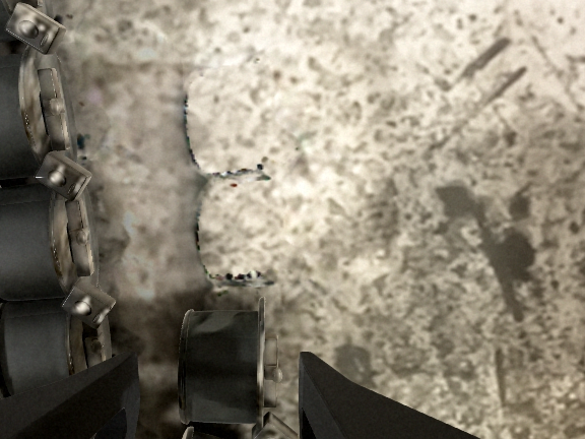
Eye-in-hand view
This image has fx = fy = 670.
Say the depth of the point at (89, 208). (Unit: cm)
Approximately 18.1cm.
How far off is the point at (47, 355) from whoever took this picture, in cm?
16.1cm from the camera.
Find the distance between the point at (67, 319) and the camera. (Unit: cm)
It's 16.0cm away.
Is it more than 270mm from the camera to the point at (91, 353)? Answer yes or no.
No
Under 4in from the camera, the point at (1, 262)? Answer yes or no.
No
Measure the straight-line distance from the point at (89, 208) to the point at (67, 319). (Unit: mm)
That's roughly 35mm.
